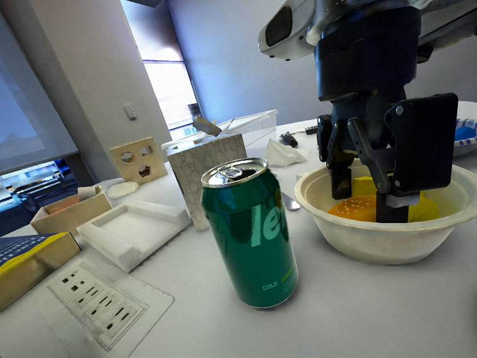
**Determine the length of the green drink can. Round it.**
~12 centimeters

**The green drink can — how wide is it in reality? Round it.**
~6 centimeters

**what depth is the tissue seen at (206, 128) at
Round it.**
~30 centimeters

**the white tray or the wooden shape sorter cube seen at (154, 164) nearer to camera**
The white tray

**What's the camera's distance to the green drink can? Round it.**
~13 centimeters

